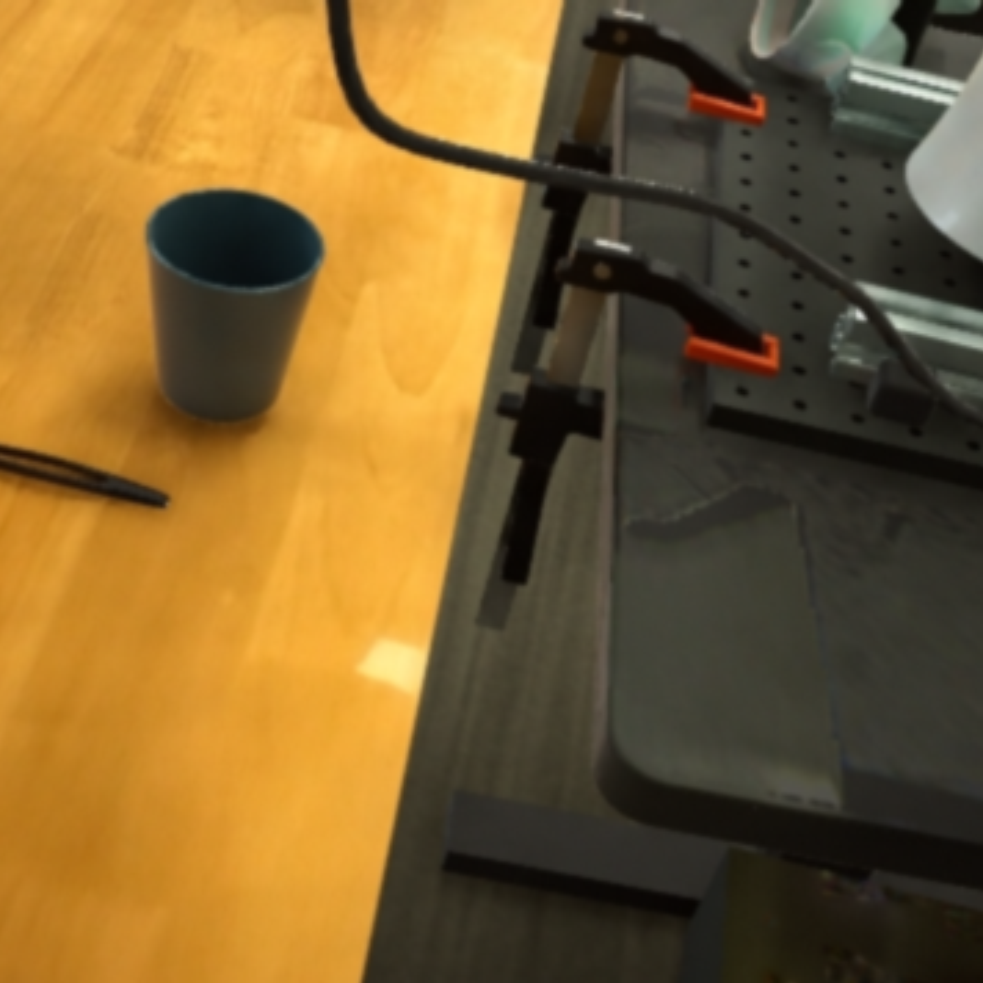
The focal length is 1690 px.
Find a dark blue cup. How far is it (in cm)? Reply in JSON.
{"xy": [260, 249], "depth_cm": 76.1}
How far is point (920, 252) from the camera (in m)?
0.83
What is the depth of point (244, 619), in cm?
67.7
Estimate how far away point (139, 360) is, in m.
0.78
